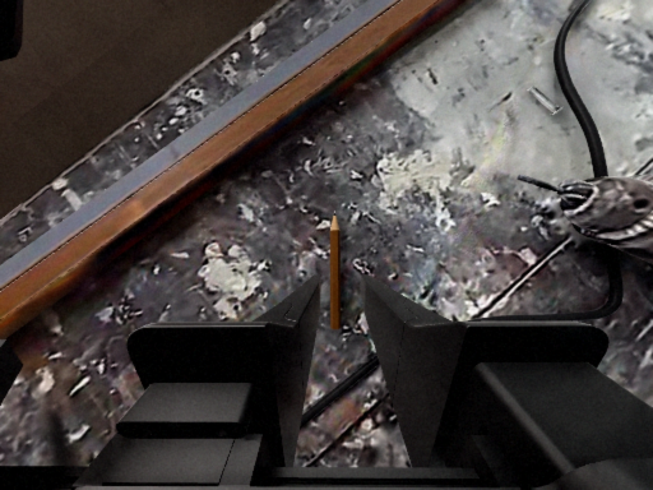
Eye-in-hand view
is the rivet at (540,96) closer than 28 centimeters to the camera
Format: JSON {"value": true}
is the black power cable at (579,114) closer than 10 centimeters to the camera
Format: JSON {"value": false}
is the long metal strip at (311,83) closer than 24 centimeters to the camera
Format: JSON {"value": true}
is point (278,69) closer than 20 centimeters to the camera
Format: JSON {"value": true}
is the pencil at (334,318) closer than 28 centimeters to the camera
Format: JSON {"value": true}
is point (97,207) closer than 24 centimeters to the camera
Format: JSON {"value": true}
